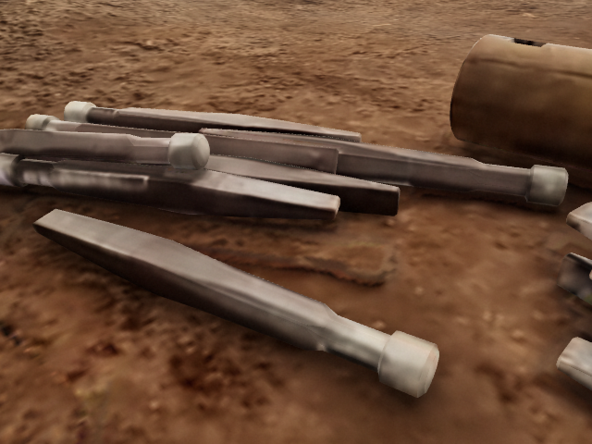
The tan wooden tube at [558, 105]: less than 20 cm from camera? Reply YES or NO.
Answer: NO
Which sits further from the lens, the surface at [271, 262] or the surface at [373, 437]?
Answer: The surface at [271, 262]
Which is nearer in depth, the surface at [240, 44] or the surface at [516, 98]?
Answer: The surface at [516, 98]
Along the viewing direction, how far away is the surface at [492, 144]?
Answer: ~31.6 cm
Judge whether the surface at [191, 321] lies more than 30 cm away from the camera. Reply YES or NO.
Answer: NO
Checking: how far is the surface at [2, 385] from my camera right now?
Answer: ~19.6 cm
